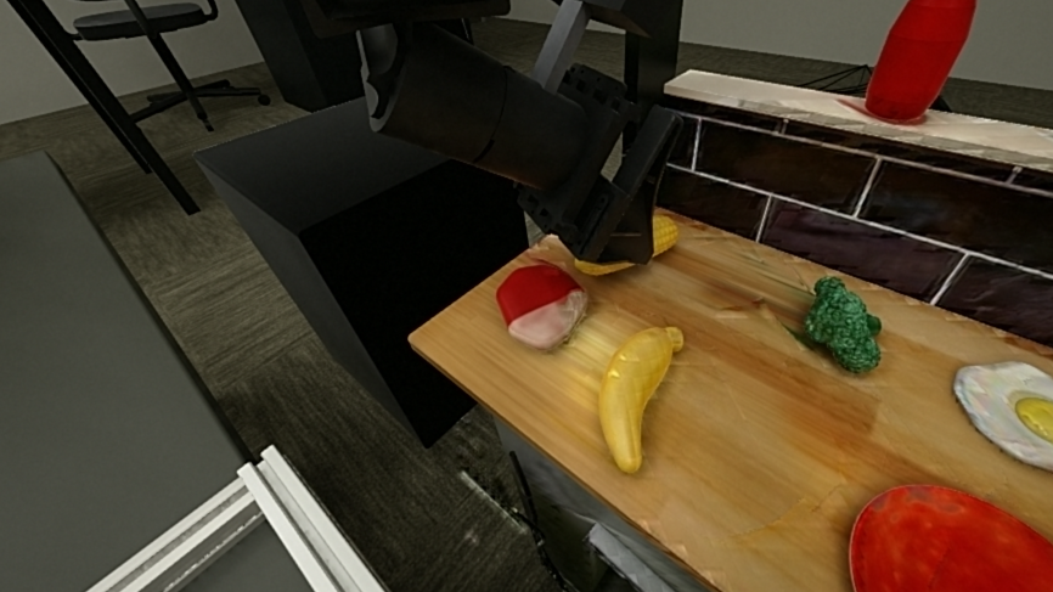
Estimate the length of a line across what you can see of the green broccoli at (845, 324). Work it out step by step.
Actual size: about 3.4 cm
Endpoints: (827, 344), (865, 304)
Size in the image = sqrt((865 - 827)^2 + (344 - 304)^2) = 55 px
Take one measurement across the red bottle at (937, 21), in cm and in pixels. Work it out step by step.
Actual size: about 3.6 cm
Endpoints: (905, 5), (967, 36)
Size in the image = sqrt((967 - 905)^2 + (36 - 5)^2) = 69 px
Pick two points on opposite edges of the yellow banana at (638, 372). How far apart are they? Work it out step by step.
Actual size: about 7.8 cm
Endpoints: (611, 450), (654, 328)
Size in the image = sqrt((654 - 611)^2 + (450 - 328)^2) = 129 px
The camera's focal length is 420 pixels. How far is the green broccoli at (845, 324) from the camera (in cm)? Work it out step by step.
Distance from the camera = focal length * actual size / size in the image = 420 * 3.4 / 55 = 26.0 cm
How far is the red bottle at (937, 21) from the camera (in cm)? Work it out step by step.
Distance from the camera = focal length * actual size / size in the image = 420 * 3.6 / 69 = 21.9 cm
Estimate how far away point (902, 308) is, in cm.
30.1
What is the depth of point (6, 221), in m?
0.485
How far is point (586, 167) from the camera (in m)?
0.242
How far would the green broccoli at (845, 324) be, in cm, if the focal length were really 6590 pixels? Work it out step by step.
Distance from the camera = focal length * actual size / size in the image = 6590 * 3.4 / 55 = 407.4 cm
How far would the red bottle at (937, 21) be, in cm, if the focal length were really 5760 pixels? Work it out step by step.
Distance from the camera = focal length * actual size / size in the image = 5760 * 3.6 / 69 = 300.5 cm
